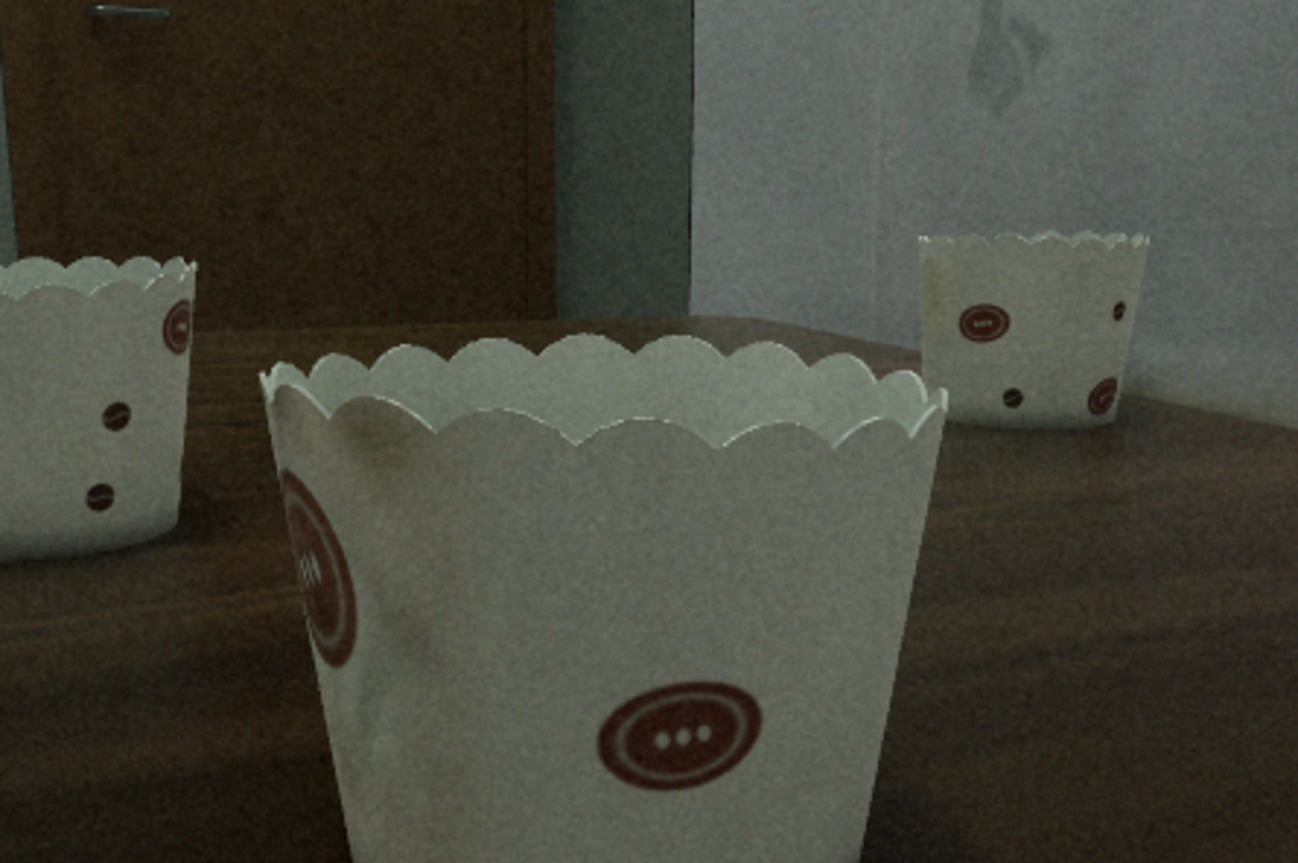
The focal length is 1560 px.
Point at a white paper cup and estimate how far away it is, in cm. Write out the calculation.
Location: (1042, 307)
Edge pixels: (921, 329), (1131, 329)
Size in pixels = 1131 - 921 = 210 px
True size ~ 5.2 cm
Depth = focal length * true size / size in pixels = 1560 * 5.2 / 210 = 38.6 cm
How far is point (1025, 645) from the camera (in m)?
0.216
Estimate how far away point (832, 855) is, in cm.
13.6
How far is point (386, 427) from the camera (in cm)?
11.5
